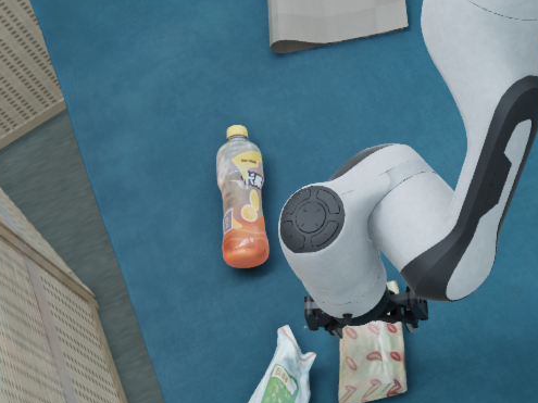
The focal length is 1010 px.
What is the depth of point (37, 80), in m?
2.436
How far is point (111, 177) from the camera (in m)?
1.582
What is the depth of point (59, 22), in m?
1.733
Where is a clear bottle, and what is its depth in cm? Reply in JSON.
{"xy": [240, 172], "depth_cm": 144.7}
